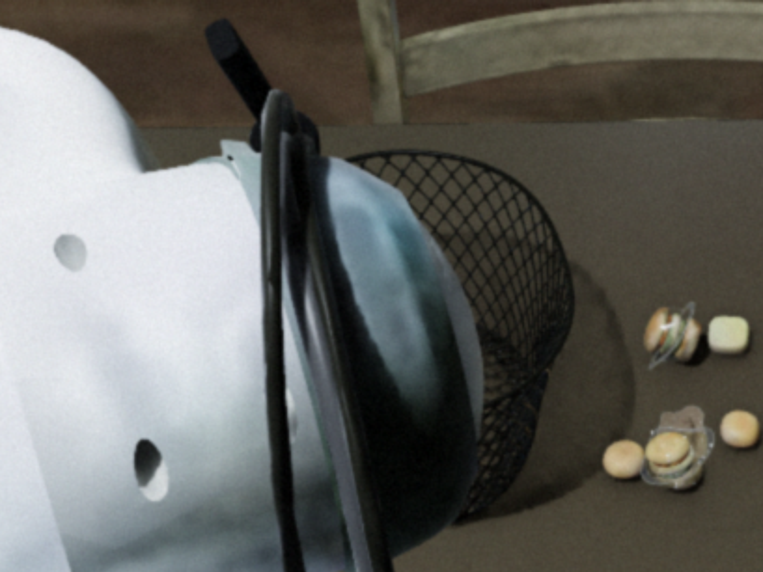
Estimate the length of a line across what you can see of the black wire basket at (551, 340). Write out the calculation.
Actual size: about 17.6 cm
Opposite edges: (439, 152), (527, 457)
Apparent size = sqrt((527 - 439)^2 + (457 - 152)^2) = 317 px
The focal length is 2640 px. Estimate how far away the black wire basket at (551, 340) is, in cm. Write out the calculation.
Depth = focal length * actual size / apparent size = 2640 * 17.6 / 317 = 146.6 cm
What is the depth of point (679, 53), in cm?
180.6
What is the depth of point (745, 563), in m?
1.389
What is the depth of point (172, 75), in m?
2.976
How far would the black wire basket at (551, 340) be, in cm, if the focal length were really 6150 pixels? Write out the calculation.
Depth = focal length * actual size / apparent size = 6150 * 17.6 / 317 = 341.5 cm
